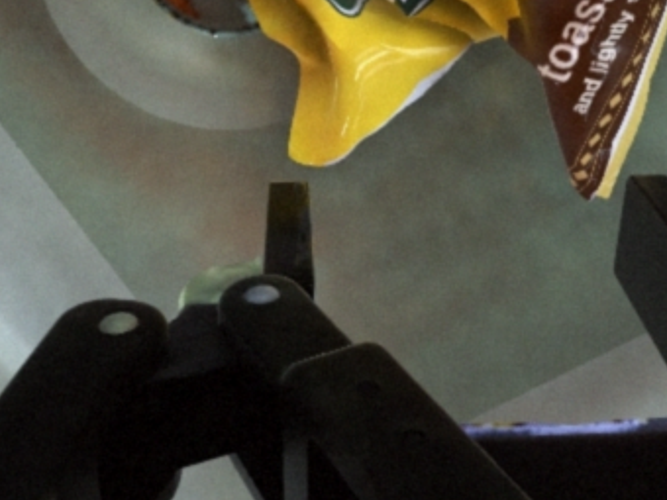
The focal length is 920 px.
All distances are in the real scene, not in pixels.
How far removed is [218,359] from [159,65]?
0.463 ft

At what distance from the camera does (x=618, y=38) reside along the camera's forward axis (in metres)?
0.18

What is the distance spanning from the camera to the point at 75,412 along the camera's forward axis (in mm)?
100

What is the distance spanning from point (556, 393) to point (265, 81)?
136 millimetres

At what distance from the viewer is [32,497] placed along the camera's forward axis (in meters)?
0.09

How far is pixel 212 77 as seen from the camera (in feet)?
0.80

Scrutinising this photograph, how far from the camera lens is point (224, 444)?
123 mm

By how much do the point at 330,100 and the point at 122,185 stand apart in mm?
76

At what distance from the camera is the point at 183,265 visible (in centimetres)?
26.5

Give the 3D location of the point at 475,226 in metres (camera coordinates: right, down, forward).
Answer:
(0.041, -0.007, 0.266)

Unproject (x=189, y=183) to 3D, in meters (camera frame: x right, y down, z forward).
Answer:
(-0.040, -0.018, 0.254)

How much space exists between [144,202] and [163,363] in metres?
0.14

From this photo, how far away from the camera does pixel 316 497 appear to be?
104 millimetres

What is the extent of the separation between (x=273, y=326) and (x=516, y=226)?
0.16m

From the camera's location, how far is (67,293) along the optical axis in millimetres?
262

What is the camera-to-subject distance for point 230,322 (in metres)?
0.12

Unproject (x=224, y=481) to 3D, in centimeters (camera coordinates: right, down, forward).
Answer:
(-3.5, 7.4, 29.7)
